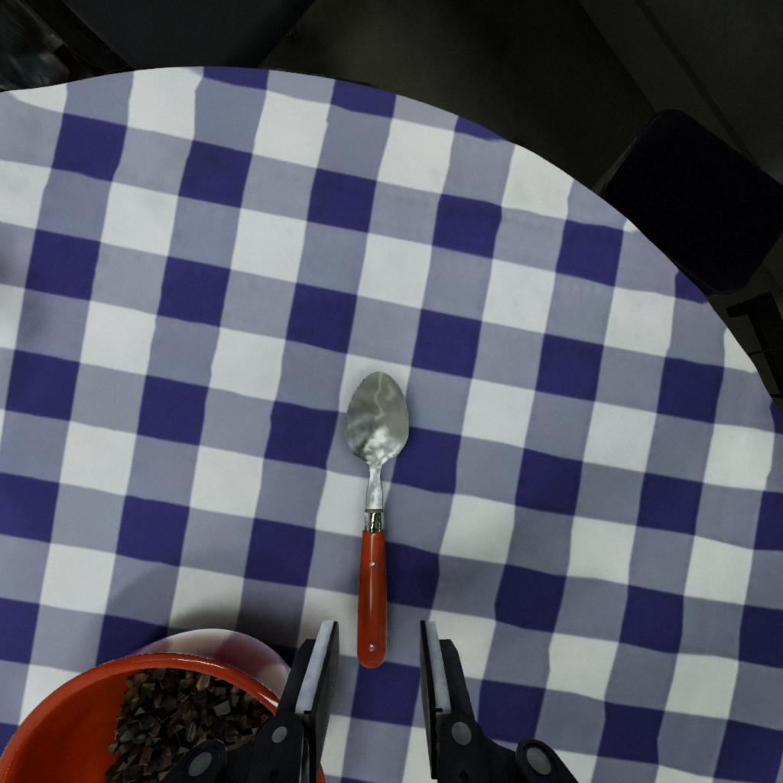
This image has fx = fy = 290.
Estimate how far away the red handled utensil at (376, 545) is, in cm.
18.6
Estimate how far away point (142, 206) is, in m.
0.197
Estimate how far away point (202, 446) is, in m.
0.198
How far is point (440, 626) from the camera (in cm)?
20.1
